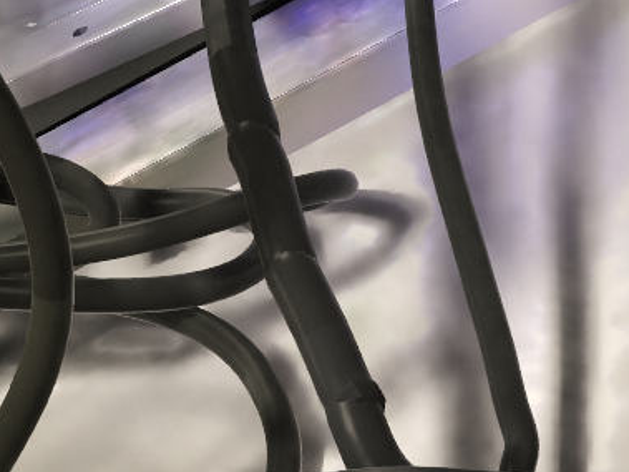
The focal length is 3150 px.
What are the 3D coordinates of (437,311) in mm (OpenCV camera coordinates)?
(23, 14, 591)

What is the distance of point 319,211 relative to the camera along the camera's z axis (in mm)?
643

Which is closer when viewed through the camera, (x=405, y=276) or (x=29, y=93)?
(x=405, y=276)

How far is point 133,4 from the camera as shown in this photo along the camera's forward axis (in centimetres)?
71.3

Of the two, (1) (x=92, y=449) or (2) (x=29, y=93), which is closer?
(1) (x=92, y=449)

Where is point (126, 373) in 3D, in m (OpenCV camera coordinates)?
(-0.037, 0.027, 0.623)

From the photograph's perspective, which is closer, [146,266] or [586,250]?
[586,250]

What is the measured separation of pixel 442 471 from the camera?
0.509 m

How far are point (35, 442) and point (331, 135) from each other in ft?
0.329

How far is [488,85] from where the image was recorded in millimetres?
657

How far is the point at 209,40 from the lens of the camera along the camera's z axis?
59.1 centimetres

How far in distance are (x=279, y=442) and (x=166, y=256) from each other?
103 mm

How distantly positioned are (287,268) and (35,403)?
0.050 metres

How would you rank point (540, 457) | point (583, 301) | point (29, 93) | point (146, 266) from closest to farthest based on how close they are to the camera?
point (540, 457) < point (583, 301) < point (146, 266) < point (29, 93)

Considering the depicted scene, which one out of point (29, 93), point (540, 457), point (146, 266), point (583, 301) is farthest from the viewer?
point (29, 93)

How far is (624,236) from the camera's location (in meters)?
0.584

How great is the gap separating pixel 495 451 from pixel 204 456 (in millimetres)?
65

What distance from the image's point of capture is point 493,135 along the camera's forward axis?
638mm

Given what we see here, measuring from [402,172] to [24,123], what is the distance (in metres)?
0.144

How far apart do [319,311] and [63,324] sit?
0.044 meters

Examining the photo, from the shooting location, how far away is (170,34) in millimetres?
706

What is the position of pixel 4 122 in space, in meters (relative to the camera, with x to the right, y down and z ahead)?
(-0.051, -0.019, 0.513)

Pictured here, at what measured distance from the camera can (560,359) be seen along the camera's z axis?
0.559 m
